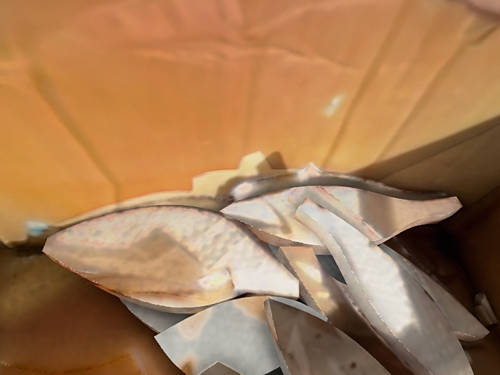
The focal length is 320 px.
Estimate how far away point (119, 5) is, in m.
0.077
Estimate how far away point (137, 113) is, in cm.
11.1
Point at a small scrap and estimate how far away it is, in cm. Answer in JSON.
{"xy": [483, 314], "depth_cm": 17.8}
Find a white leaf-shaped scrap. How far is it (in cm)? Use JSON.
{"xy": [409, 303], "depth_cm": 13.6}
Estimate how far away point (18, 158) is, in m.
0.118
